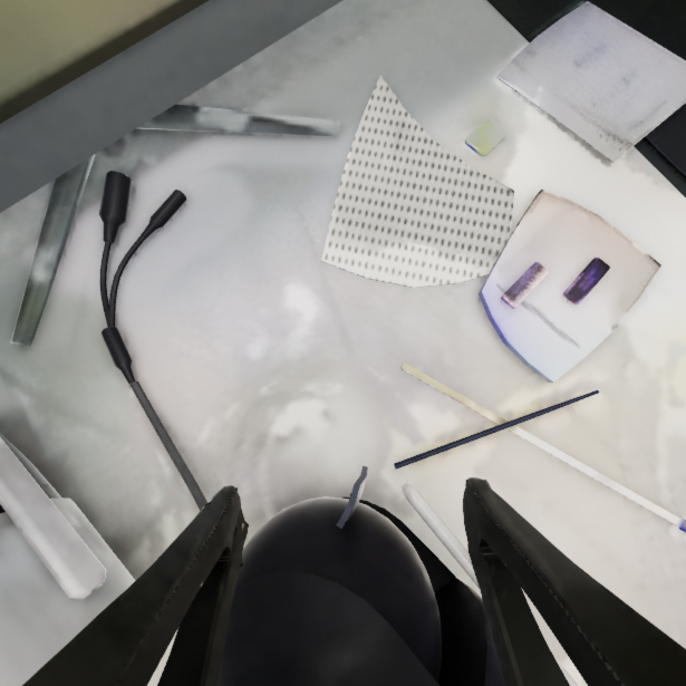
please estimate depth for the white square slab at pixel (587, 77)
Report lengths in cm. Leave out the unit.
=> 28.0
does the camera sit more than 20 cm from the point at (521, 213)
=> Yes
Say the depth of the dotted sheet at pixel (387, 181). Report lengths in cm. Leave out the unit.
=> 26.5
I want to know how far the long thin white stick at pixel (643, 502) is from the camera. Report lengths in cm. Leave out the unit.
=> 22.1
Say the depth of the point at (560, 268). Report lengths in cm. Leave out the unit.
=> 24.5
